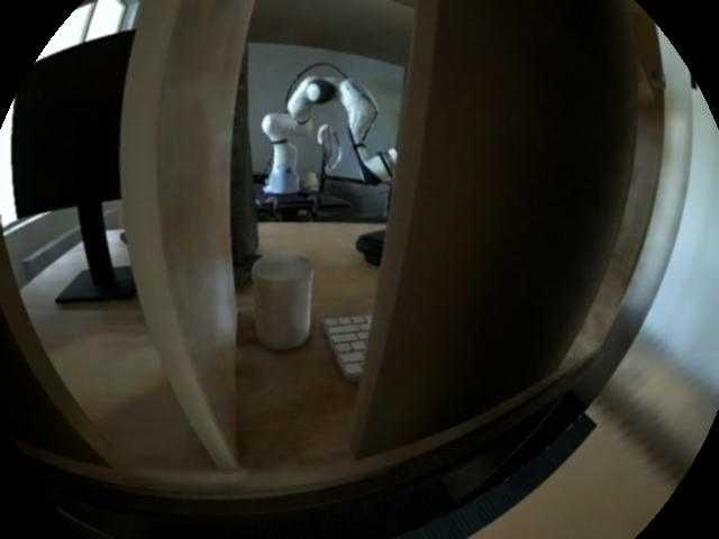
depth from camera for the white cylinder at 287,303
Answer in a sentence.
From where the picture was taken, the white cylinder at 287,303 is about 26.7cm away.
I want to know how far the point at 599,129 is from the camera. Answer in a sentence.
The distance between the lens and the point at 599,129 is 12.4cm.
checking depth order, the point at 619,192 or the point at 290,128 nearer the camera? Answer in a sentence.
Of the point at 290,128 and the point at 619,192, the one nearer the lens is the point at 619,192.
Report the depth value at the point at 586,81. Answer in a sentence.
The photo places the point at 586,81 at a depth of 10.2cm.
I'd like the distance from the camera to the point at 482,168. Answer in a sentence.
The depth of the point at 482,168 is 10.3cm.
In this photo, does the point at 246,325 lie less than 40cm from the point the shot was taken from?
Yes
Give the depth of the point at 72,303 relative to the camera. Answer in a sentence.
As far as I can tell, the point at 72,303 is 28.0cm from the camera.
